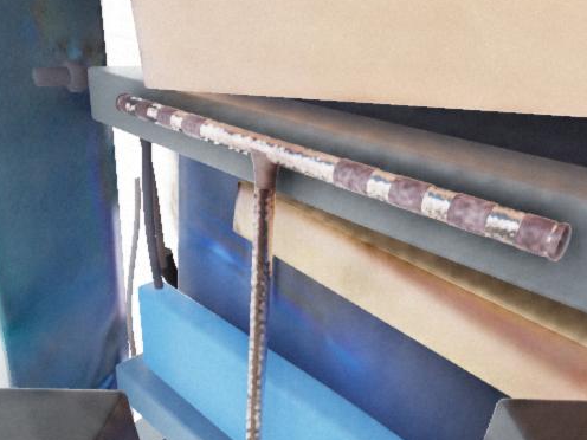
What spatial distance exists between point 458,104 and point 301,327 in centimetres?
13.6

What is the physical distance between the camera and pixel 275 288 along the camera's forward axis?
8.74 inches

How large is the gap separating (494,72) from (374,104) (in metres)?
0.062

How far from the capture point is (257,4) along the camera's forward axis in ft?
0.432

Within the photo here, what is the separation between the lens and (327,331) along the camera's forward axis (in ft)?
0.665

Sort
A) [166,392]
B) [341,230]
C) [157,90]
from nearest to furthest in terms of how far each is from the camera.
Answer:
[341,230]
[157,90]
[166,392]

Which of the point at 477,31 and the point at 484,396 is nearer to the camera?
the point at 477,31

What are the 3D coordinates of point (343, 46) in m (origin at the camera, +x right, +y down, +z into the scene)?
(0.013, -0.043, 0.119)

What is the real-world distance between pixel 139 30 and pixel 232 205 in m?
0.090

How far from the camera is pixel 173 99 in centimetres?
18.4

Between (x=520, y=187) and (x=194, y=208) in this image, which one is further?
(x=194, y=208)

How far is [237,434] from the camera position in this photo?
243 millimetres

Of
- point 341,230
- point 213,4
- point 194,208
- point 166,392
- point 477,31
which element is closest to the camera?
point 477,31

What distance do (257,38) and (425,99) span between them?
0.177 feet

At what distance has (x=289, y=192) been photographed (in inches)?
6.08

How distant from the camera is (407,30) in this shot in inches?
4.21

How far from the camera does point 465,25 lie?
9.9cm

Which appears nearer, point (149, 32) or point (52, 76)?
point (149, 32)

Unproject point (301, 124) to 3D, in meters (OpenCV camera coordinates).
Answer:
(0.002, -0.029, 0.145)

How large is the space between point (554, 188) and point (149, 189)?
19.6cm

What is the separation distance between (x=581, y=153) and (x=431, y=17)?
5.4 cm

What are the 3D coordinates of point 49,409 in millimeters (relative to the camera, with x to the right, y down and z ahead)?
(-24, 18, 46)

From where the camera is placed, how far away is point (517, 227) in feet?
0.320
